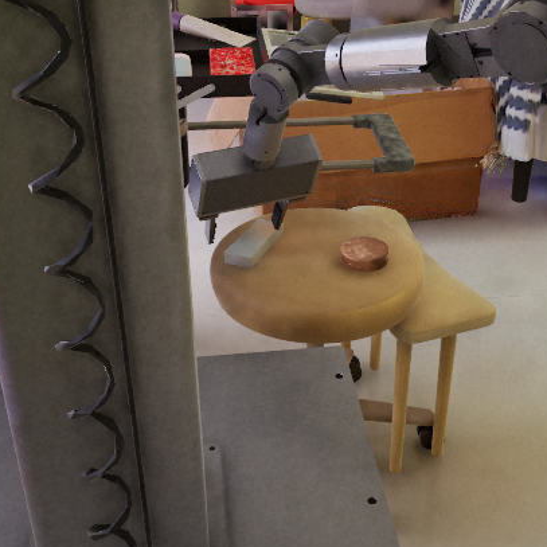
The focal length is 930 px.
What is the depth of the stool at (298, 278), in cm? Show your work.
Real size ≈ 31.4 cm
Opposite edges: (209, 278), (424, 278)
Size in the image = 424 − 209 = 215 px
Distance from the camera = focal length × real size ÷ size in the image = 930 × 31.4 ÷ 215 = 135.8 cm
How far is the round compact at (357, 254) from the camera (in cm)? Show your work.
Real size ≈ 7.0 cm
Opposite edges: (340, 254), (388, 254)
Size in the image = 388 − 340 = 48 px
Distance from the camera = focal length × real size ÷ size in the image = 930 × 7.0 ÷ 48 = 135.6 cm
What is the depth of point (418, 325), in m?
1.353
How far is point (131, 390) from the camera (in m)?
0.699
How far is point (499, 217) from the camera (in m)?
2.328
